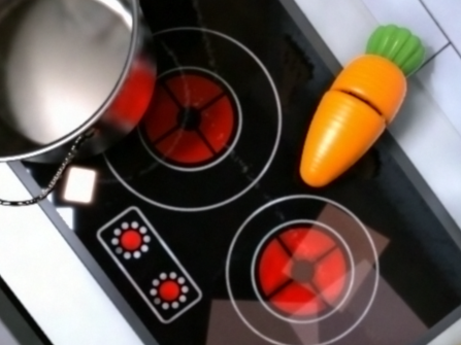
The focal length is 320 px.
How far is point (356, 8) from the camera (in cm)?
19.6
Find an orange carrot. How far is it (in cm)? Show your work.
Location: (349, 119)
Opposite edges: (309, 127), (363, 154)
Span in the image = √((363 - 309)² + (154 - 127)²) = 60 px
Physical span ≈ 3.1 cm
Depth = focal length · physical span / span in the image = 320 · 3.1 / 60 = 16.5 cm
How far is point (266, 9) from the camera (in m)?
0.190
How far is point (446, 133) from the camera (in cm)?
19.9
